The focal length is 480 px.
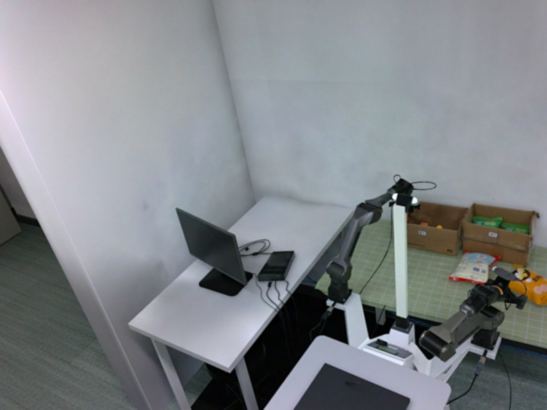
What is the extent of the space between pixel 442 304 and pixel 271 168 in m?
1.277

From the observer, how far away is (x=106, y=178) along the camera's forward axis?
209.6cm

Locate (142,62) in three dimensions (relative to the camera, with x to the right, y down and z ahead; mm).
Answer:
(-586, -639, 2159)

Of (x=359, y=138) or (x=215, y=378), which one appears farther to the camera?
(x=359, y=138)

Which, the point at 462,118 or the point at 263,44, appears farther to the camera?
the point at 263,44

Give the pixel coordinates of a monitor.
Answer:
[206, 238]

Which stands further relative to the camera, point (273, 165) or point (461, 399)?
point (273, 165)

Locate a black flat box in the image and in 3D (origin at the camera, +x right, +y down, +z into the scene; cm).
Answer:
(278,271), at (2.4, 31.9, 230.8)

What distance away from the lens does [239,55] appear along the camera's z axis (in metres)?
2.560

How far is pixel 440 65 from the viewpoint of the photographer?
2.063 m

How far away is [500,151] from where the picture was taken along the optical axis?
2131mm

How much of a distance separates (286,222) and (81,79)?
1.303m

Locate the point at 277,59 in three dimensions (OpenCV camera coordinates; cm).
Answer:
(2.0, -74.3, 245.6)

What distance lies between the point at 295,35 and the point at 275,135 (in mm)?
592

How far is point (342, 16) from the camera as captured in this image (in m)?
2.169

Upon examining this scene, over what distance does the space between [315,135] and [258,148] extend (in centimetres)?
40.6

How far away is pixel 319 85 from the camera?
7.923 ft

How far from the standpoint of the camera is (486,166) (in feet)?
7.211

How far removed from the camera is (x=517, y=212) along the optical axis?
2.217 m

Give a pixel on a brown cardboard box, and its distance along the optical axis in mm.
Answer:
(507, 239), 2119 mm
